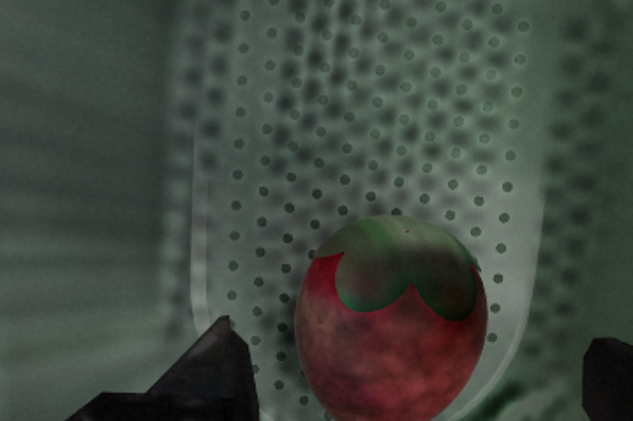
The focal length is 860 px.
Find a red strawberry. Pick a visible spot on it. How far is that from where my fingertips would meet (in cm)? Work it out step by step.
Where the fingertips would meet: at (398, 355), depth ≈ 19.9 cm
Red strawberry: at (417, 309), depth ≈ 20.0 cm
Ahead = object depth - fingertip depth = 20.0 - 19.9 = 0.1 cm
Right of the fingertips ≈ 0.5 cm
Down from the fingertips ≈ -1.1 cm
Straight-line distance = √(ahead² + right² + down²) = √(0.1² + 0.5² + (-1.1)²) = 1.2 cm
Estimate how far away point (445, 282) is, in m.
0.202
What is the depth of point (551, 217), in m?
0.243
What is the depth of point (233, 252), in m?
0.248
